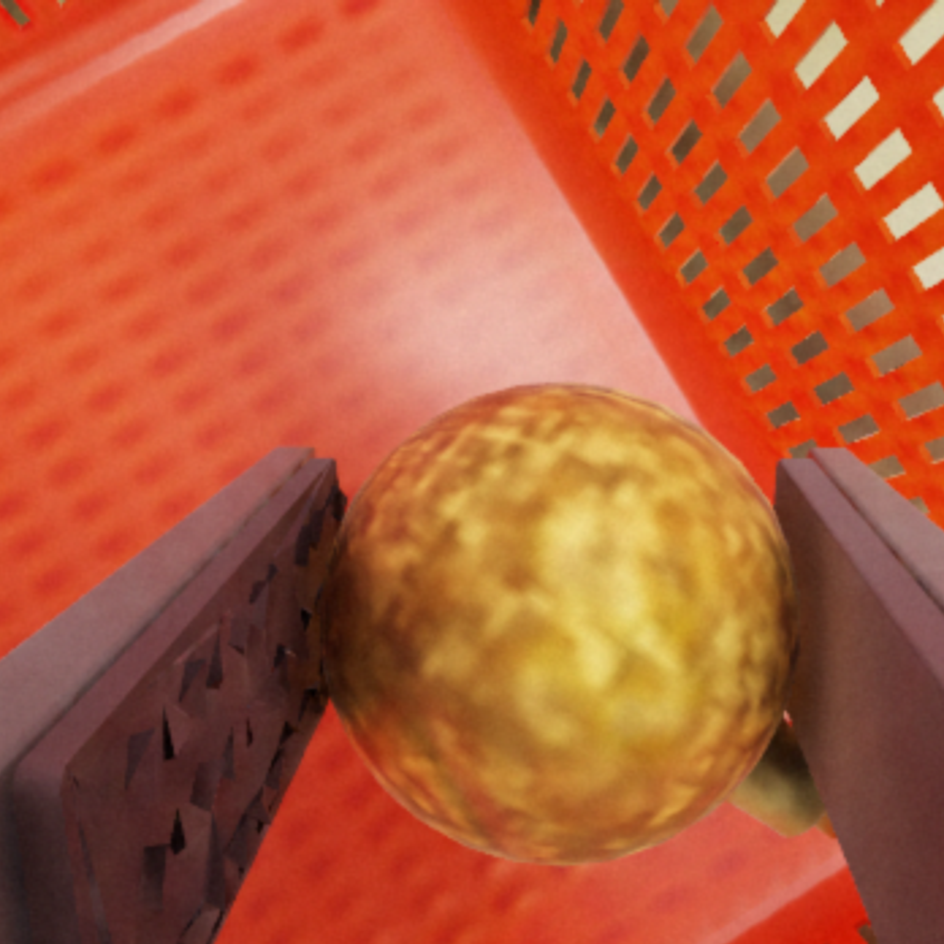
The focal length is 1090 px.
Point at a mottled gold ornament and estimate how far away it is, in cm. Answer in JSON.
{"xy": [600, 571], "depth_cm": 7.1}
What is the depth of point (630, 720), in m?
0.072
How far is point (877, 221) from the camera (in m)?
0.134
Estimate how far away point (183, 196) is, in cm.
18.7
